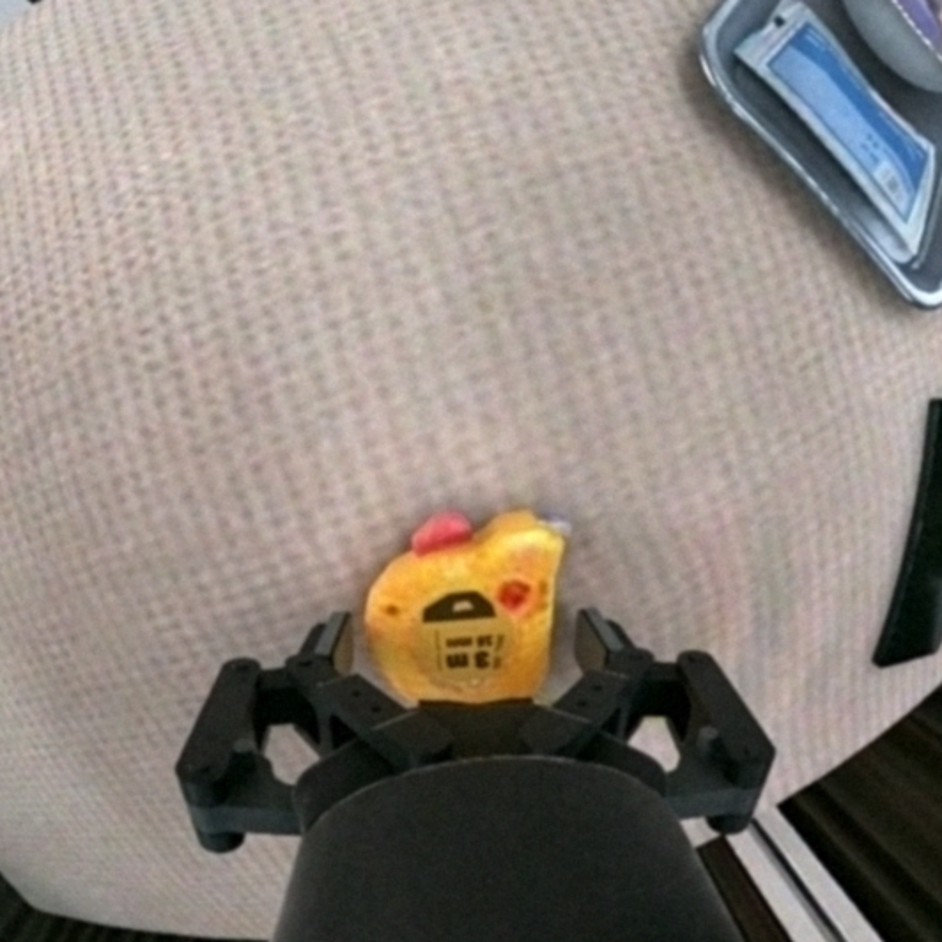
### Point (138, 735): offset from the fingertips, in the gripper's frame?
16.7 cm left, then 8.5 cm down, then 1.1 cm forward

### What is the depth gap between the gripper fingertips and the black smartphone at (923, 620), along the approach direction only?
0.9 cm

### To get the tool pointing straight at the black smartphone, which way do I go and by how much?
27.9 cm right, then 4.1 cm down

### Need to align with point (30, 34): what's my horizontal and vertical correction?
24.4 cm left, then 30.0 cm up

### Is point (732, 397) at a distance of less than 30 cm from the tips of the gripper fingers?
Yep

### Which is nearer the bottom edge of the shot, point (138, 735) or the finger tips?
Point (138, 735)

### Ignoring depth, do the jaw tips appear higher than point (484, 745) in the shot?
Yep

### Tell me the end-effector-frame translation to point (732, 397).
11.5 cm right, then 9.0 cm up, then 1.4 cm forward

